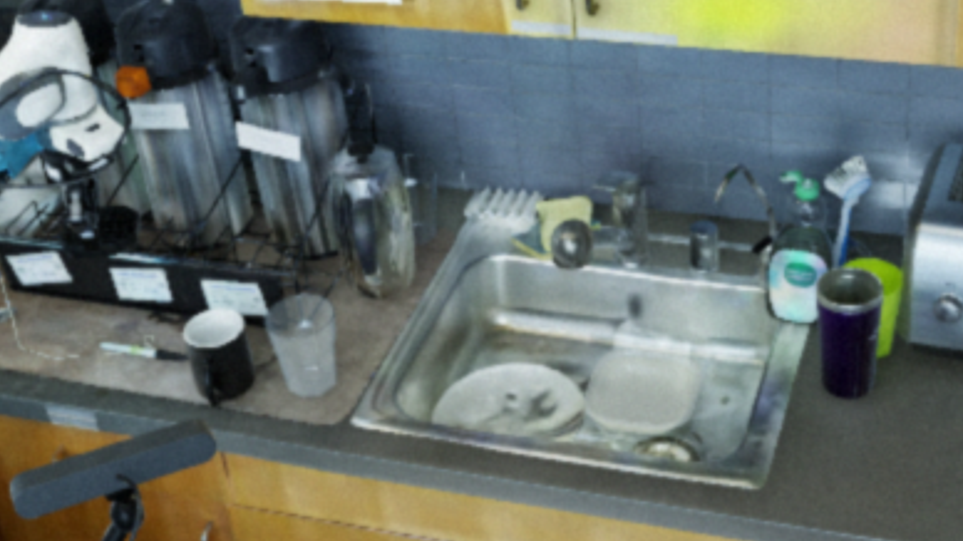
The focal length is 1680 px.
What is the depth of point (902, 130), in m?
2.365
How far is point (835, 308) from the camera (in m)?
2.089
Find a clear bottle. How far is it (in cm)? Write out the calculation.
Location: (795, 304)
Opposite edges: (772, 244), (833, 254)
Size in pixels = √((833 − 772)² + (254 − 244)²) = 62 px
Physical size ≈ 8.1 cm
Depth = focal length × physical size ÷ size in pixels = 1680 × 8.1 ÷ 62 = 219.5 cm
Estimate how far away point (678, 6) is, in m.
2.012
